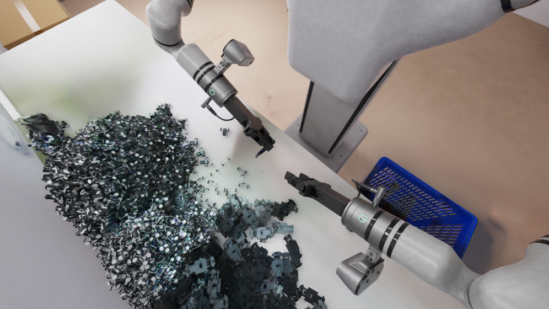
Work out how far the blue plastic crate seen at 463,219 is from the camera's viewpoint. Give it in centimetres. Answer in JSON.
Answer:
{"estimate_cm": 87.5}
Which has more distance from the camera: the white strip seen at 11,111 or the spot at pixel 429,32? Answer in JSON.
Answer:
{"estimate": "white strip seen at 11,111"}
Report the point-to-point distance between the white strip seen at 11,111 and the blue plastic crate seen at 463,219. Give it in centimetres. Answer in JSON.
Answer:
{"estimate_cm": 187.4}
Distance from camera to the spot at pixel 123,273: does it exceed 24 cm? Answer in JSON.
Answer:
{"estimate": true}
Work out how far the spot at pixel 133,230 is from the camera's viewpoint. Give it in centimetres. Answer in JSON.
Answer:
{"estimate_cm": 46.2}
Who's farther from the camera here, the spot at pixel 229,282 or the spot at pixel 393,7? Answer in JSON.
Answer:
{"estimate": "spot at pixel 229,282"}
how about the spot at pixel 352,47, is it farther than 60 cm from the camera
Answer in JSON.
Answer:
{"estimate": false}
